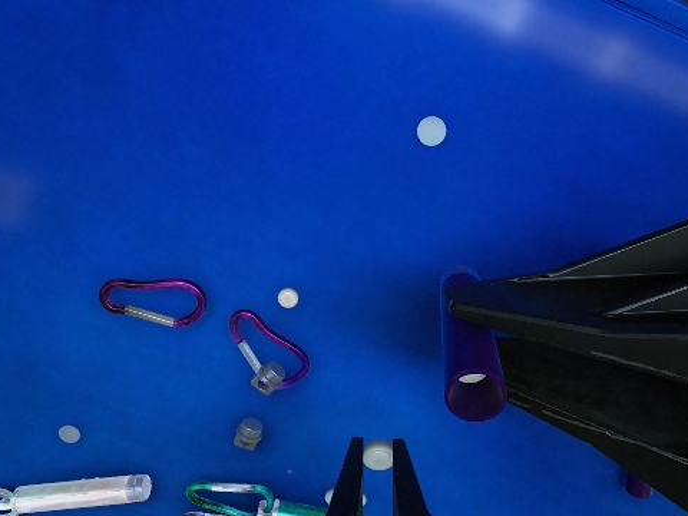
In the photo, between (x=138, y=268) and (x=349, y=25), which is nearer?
(x=349, y=25)

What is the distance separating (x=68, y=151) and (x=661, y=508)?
0.347 meters

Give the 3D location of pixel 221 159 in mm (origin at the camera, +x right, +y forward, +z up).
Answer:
(-51, 230, 41)

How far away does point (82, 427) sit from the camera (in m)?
0.274

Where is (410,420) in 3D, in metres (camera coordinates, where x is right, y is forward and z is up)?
(0.034, 0.271, -0.082)

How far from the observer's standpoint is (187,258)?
0.802ft

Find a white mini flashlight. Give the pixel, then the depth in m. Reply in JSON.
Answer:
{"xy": [48, 496], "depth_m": 0.274}

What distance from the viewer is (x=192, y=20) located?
21.2 cm

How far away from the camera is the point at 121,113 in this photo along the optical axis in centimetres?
22.4

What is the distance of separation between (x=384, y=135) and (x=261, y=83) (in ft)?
0.177

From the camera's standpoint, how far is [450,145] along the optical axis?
0.742 ft

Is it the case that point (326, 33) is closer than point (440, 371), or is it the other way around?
point (326, 33)

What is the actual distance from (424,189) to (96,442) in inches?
8.04

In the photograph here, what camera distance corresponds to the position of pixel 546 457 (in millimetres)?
278

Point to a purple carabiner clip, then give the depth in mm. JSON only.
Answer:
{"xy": [106, 301], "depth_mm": 247}

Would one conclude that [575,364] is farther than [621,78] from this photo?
No

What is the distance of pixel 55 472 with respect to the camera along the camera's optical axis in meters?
0.283

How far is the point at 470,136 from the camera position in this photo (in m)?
0.225

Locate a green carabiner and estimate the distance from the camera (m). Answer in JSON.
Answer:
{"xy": [191, 489], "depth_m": 0.281}

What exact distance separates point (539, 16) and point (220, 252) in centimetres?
16.5

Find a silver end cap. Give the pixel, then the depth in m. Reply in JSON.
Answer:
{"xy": [251, 430], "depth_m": 0.260}

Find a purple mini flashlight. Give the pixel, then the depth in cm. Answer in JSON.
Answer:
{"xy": [469, 403], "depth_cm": 11.6}
